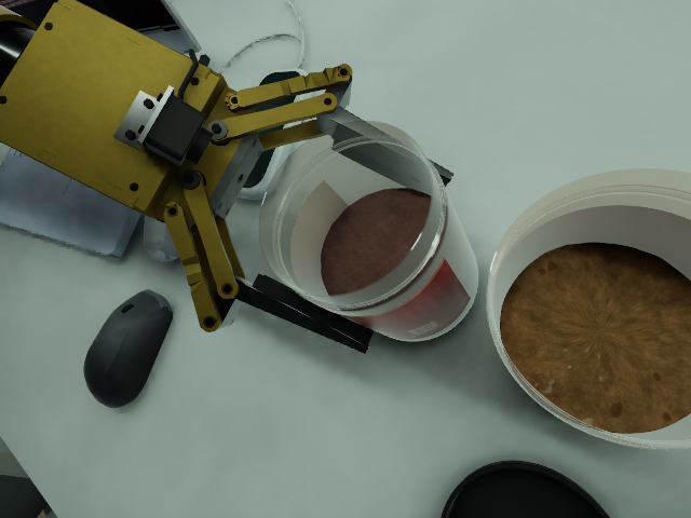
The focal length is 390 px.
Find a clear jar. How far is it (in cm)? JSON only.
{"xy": [342, 222], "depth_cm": 23.1}
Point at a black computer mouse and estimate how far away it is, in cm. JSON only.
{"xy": [110, 358], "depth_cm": 31.7}
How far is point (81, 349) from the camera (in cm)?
39.1
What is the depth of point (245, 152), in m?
0.21
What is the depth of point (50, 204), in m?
0.47
